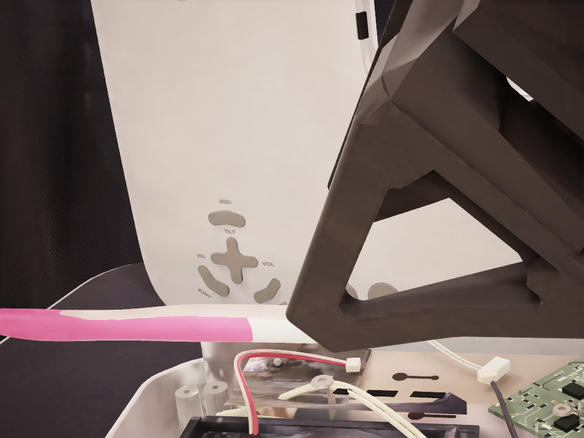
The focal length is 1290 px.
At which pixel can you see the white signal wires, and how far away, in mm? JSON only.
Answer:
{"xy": [503, 365], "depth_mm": 461}

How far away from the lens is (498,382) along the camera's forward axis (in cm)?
46.5

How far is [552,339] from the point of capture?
1.829 feet

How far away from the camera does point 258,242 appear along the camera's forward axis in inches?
24.10

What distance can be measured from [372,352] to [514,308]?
257mm

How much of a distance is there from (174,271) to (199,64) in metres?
0.116

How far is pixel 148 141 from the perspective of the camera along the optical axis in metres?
0.622

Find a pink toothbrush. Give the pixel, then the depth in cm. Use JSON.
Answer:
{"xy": [271, 325], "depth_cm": 31.7}

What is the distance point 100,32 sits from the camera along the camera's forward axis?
0.610 metres

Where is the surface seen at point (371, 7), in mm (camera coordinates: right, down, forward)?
(33, -87, 532)

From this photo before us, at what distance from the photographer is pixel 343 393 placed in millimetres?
425

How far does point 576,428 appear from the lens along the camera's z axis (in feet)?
1.361

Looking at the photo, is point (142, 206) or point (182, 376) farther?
point (142, 206)

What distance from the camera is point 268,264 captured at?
0.614 m

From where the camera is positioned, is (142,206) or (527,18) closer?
(527,18)

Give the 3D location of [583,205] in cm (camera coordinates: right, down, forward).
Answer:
(5.0, -0.2, 22.0)

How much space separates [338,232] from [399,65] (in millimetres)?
48

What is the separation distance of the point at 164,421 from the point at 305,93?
15.4 cm

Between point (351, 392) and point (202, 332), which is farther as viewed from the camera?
point (351, 392)
